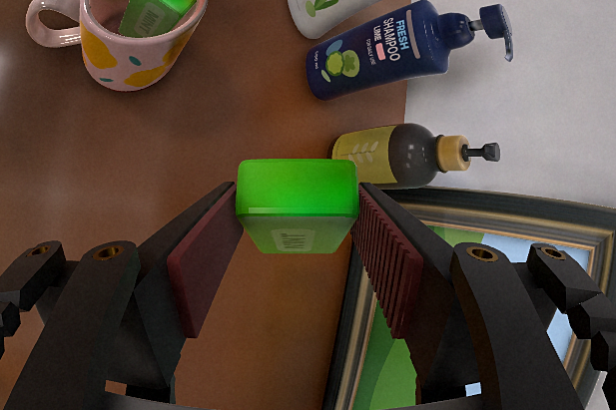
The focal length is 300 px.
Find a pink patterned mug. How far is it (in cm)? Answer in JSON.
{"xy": [100, 39], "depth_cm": 13.1}
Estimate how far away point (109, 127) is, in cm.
22.1
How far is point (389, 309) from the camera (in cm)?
6.9
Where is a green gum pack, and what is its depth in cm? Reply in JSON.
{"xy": [314, 205], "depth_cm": 10.4}
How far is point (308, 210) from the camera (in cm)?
10.4
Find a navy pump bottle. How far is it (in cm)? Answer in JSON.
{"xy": [355, 65], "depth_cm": 27.4}
